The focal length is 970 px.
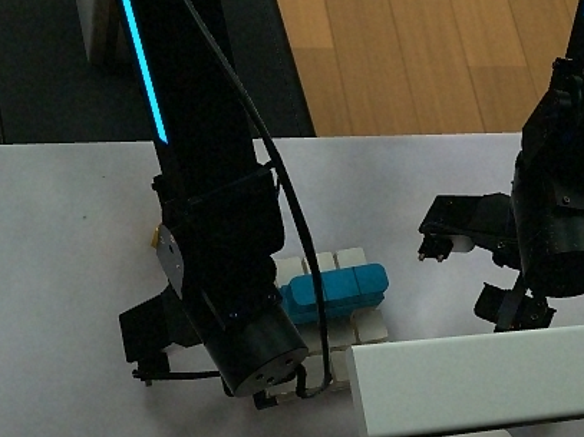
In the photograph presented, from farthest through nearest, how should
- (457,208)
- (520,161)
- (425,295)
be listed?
1. (425,295)
2. (457,208)
3. (520,161)

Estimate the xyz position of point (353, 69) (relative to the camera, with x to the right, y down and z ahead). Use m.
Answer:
(0.127, -0.306, 1.983)

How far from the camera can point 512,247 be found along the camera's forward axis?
2.528ft

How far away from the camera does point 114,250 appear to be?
90.1 centimetres

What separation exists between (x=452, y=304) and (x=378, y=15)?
1.219 metres

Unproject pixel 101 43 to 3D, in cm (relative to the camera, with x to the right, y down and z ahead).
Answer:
(-29.1, -26.8, 149.5)

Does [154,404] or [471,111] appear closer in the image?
[154,404]

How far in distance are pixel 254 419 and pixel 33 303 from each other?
0.719ft

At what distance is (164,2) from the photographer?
55.1 centimetres

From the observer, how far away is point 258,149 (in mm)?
980

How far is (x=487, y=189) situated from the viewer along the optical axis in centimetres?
102.3

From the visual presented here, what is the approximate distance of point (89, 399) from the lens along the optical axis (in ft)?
2.754

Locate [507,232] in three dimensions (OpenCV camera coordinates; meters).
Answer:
(0.173, 0.012, 0.774)

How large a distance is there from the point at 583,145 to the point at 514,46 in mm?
1531

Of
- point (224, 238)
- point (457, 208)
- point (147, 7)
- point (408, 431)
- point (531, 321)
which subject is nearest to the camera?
point (408, 431)

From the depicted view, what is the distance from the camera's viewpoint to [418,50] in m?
2.043

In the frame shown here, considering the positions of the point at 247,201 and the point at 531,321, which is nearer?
the point at 247,201

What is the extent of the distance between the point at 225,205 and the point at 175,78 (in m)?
0.094

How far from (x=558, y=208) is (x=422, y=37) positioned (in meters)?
1.451

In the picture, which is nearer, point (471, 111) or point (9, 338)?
point (9, 338)

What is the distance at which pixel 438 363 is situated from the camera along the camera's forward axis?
0.480m

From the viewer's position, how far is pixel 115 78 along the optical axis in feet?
5.061

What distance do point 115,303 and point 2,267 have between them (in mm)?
103
